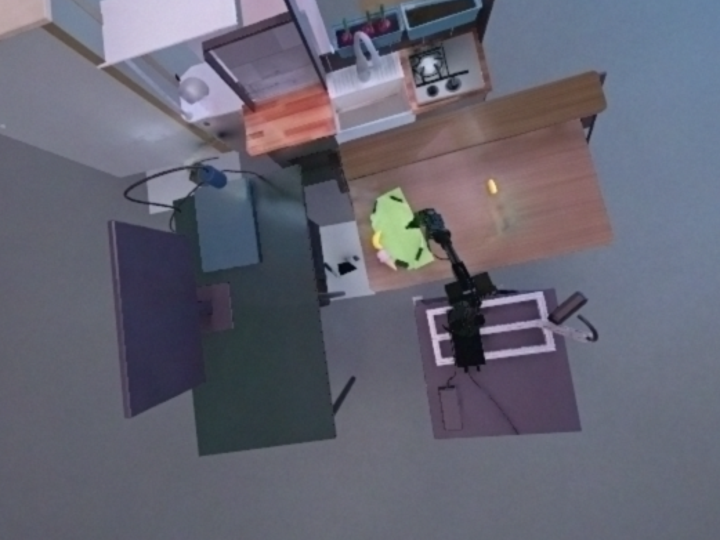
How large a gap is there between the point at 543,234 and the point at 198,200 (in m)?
1.328

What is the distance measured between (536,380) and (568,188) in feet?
2.102

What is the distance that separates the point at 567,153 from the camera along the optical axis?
1054 millimetres

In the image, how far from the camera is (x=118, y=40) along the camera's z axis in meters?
1.198

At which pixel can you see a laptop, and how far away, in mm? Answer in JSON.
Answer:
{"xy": [232, 220], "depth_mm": 1292}

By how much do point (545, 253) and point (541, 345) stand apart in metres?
0.304

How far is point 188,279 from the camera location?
3.793ft

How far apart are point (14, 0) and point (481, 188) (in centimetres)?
167.1

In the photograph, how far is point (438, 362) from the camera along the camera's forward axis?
1114 mm

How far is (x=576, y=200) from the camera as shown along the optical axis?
1044mm

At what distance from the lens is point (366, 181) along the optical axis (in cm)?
115.5

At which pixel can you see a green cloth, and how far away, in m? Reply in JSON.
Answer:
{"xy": [404, 250], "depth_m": 1.121}

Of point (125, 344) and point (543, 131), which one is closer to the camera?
point (125, 344)

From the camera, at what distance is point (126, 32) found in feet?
3.916

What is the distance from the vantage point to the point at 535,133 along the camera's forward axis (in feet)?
3.518

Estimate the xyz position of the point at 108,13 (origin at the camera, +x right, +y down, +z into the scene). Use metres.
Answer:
(-0.991, -1.011, 1.211)

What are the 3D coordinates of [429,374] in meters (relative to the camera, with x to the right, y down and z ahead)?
(0.242, 0.371, 1.129)

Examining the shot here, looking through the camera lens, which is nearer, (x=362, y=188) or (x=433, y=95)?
(x=362, y=188)

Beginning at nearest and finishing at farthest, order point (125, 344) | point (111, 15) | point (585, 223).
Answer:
point (125, 344) < point (585, 223) < point (111, 15)
